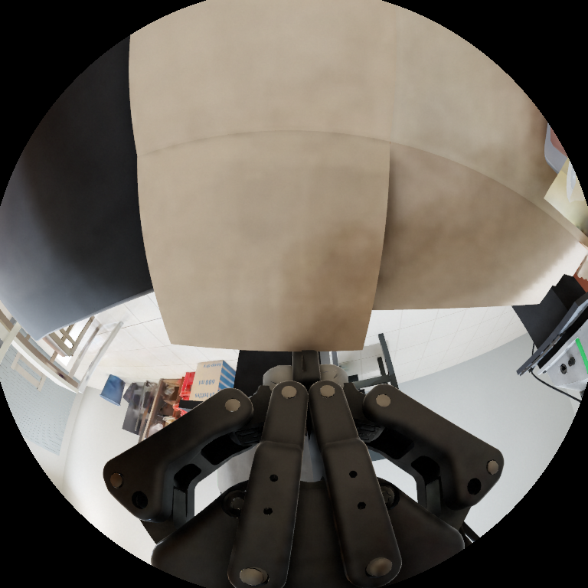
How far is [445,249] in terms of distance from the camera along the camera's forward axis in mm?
77

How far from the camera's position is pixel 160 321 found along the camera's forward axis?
1405 millimetres

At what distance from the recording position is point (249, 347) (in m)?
0.084

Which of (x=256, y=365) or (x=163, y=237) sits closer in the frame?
(x=163, y=237)

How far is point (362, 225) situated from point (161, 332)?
1.865 m

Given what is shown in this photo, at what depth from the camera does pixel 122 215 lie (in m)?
0.069

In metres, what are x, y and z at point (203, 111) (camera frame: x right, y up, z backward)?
(-0.028, 0.056, -0.043)

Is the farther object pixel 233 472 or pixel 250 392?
pixel 250 392

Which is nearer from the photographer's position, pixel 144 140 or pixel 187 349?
pixel 144 140

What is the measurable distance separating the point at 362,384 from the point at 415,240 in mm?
1426

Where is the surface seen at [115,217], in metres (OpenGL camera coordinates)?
(-0.083, 0.036, -0.069)

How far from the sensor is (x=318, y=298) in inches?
2.92

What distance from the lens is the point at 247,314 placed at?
3.04 inches

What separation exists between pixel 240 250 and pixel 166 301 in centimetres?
3.9

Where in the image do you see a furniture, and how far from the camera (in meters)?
(384, 380), 1.252 meters

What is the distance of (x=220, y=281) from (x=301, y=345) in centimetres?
4.0

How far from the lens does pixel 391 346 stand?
1.647 metres

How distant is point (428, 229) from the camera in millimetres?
71
